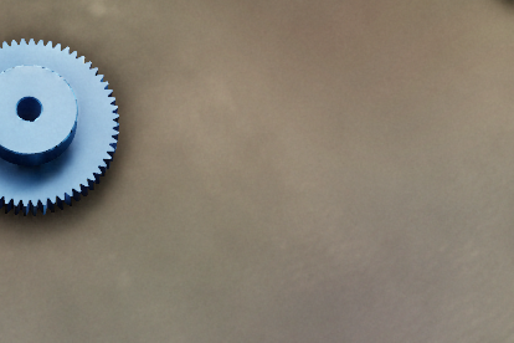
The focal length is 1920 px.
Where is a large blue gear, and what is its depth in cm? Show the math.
Pixel: (66, 168)
Endpoints: (28, 44), (28, 212)
Size in pixels = 212 - 44 = 168 px
Actual size ~ 6.1 cm
Depth = focal length * actual size / size in pixels = 1920 * 6.1 / 168 = 69.7 cm
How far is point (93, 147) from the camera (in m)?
0.662
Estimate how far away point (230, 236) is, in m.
0.665
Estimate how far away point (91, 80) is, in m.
0.672
